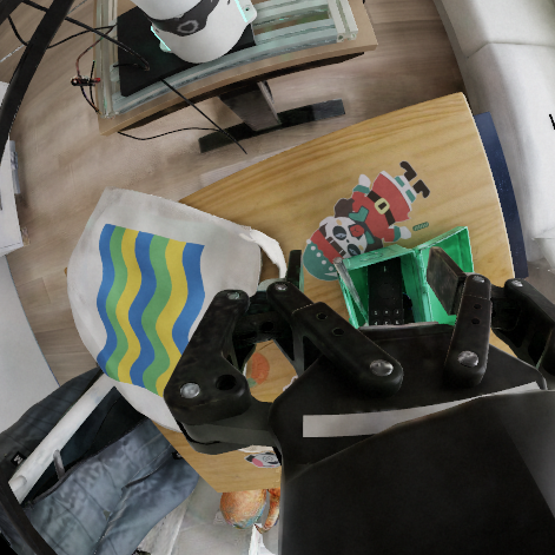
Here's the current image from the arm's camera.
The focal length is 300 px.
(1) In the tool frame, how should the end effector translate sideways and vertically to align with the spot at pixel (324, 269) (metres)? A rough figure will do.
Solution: To center the spot at pixel (324, 269) on the tool axis, the gripper moves 0.02 m left and 0.08 m down.
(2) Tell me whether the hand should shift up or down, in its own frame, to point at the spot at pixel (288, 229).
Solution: For pointing at the spot at pixel (288, 229), the required vertical shift in the gripper frame is down.
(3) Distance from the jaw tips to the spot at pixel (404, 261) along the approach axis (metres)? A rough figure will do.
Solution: About 0.12 m.
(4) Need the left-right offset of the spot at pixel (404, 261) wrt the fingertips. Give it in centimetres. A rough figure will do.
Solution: Roughly 7 cm right for the spot at pixel (404, 261).
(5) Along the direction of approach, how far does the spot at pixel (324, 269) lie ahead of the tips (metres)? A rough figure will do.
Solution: Roughly 0.14 m ahead of the tips.
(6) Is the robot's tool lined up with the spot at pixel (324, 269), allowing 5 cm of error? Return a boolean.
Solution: false
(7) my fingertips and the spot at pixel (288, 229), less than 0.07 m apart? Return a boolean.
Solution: false
